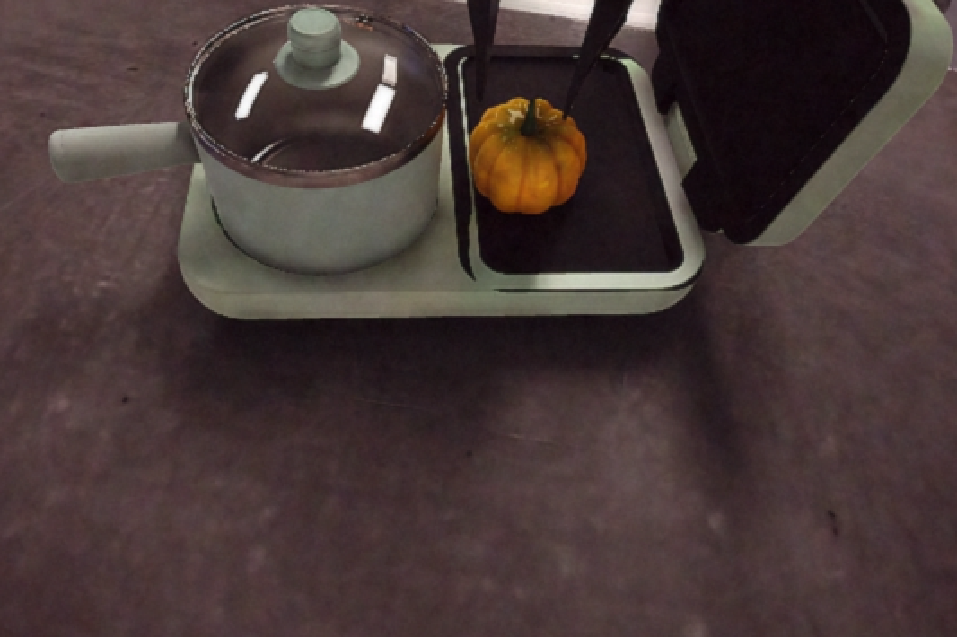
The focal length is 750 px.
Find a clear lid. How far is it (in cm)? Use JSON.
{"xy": [320, 69], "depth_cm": 43.0}
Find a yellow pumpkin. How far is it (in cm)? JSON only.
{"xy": [539, 160], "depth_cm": 49.4}
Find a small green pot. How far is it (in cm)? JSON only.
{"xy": [374, 210], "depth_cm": 44.7}
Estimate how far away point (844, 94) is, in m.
0.41
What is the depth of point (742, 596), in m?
0.44
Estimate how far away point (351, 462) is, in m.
0.47
